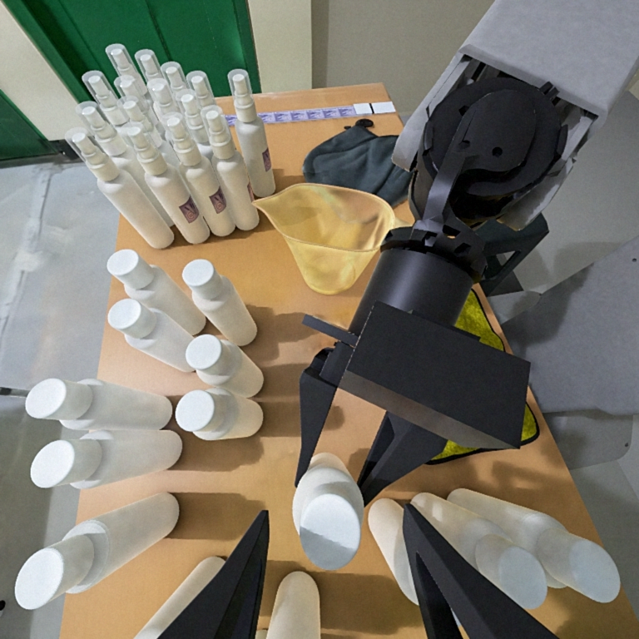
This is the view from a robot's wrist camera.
**Is the TCP nearer the white spray bottle near (106, 170) or pixel (473, 103)?**
pixel (473, 103)

**Are the jaws nearer the white bottle near (136, 410) or the yellow plastic measuring jug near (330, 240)?**
white bottle

**What's the straight-line gap from fingertip to pixel (310, 637) in cm? Digits only.**
13.4

